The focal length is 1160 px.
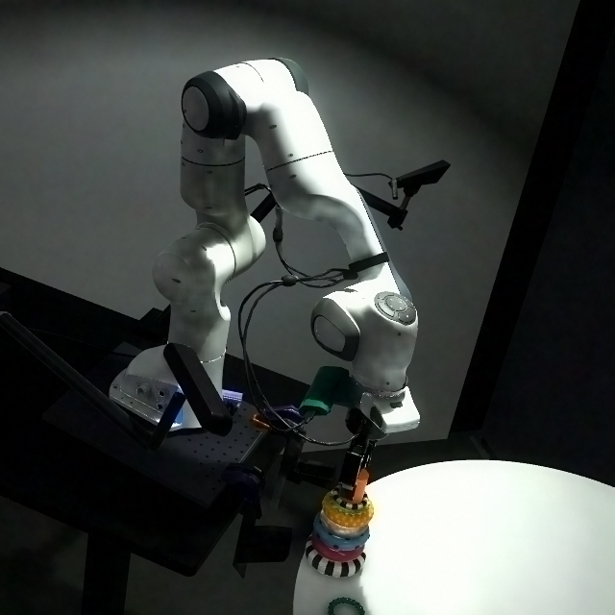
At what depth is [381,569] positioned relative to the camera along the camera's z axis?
2001 mm

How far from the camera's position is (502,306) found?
150.35 inches

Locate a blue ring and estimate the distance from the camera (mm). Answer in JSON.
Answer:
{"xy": [324, 536], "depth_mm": 1942}

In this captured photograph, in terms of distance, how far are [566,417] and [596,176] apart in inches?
28.79

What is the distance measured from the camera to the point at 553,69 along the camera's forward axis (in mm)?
3321

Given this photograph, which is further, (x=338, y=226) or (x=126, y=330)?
(x=126, y=330)

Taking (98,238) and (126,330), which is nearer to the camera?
(126,330)

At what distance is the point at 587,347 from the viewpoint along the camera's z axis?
3388mm

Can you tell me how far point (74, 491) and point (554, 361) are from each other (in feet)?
6.30

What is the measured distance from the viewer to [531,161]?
352.1 cm

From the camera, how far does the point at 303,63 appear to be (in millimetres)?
3047

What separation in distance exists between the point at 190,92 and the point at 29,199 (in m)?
1.32

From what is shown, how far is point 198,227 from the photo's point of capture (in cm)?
206.5

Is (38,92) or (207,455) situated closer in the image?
(207,455)

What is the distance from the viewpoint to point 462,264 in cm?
362.1

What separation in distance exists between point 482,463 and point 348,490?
51.7cm

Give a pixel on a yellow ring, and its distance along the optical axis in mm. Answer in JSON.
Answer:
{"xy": [330, 514], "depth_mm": 1924}

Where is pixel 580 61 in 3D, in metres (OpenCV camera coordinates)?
(0.793, -0.712, 3.374)

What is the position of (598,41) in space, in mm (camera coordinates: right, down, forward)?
(838, -766, 3354)
